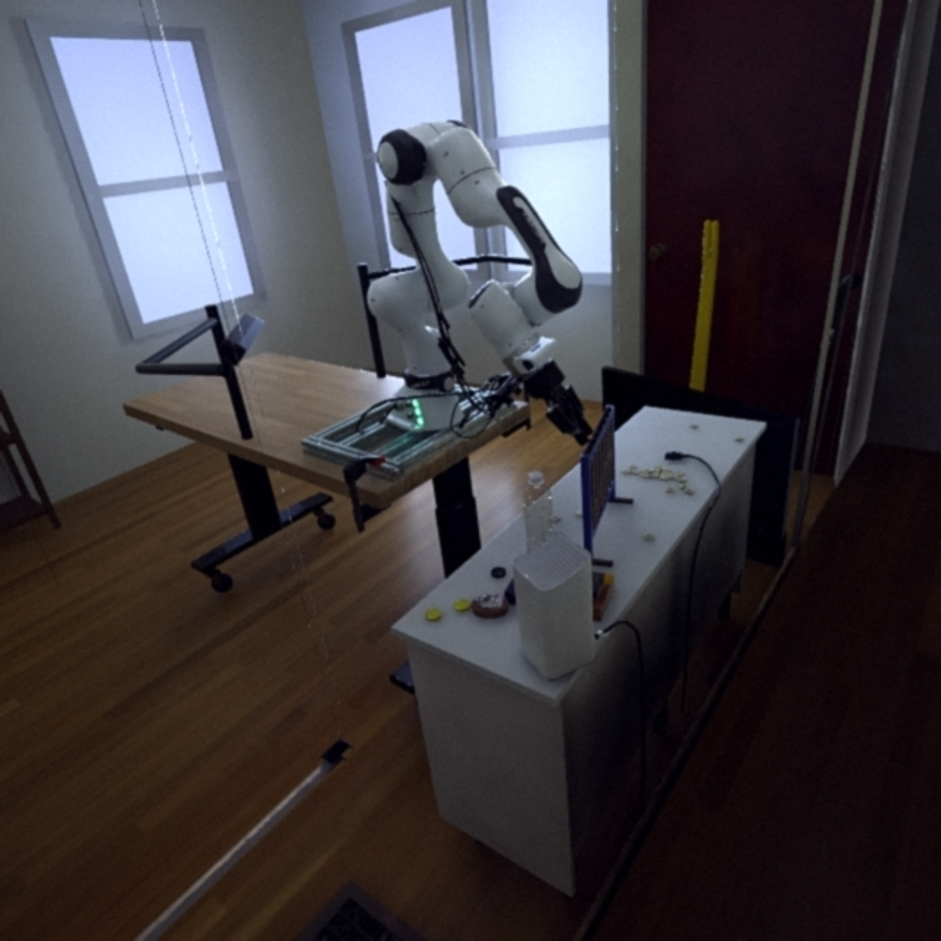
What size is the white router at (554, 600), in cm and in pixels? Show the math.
Physical size: about 23.1 cm
Endpoints: (548, 536), (563, 676)
Size in the image = sqrt((563 - 548)^2 + (676 - 536)^2) = 141 px
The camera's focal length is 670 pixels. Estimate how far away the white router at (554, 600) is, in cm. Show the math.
Depth = focal length * physical size / size in the image = 670 * 23.1 / 141 = 109.8 cm
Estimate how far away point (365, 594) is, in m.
2.454
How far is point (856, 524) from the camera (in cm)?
252.0
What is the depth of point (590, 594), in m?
1.060
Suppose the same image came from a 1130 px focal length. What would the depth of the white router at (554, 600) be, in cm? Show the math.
Depth = focal length * physical size / size in the image = 1130 * 23.1 / 141 = 185.1 cm
